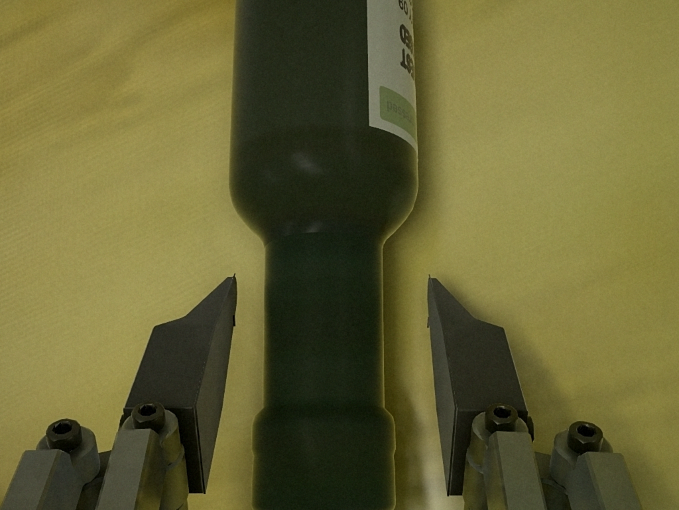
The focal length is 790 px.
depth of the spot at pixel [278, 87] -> Approx. 18.1 centimetres
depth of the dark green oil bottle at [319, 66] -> Approx. 18.0 centimetres
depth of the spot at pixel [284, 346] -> Approx. 17.4 centimetres
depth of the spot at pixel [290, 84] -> Approx. 18.0 centimetres
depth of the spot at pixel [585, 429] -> Approx. 12.7 centimetres
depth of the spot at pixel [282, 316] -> Approx. 17.6 centimetres
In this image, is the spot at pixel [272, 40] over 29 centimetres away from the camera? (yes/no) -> No
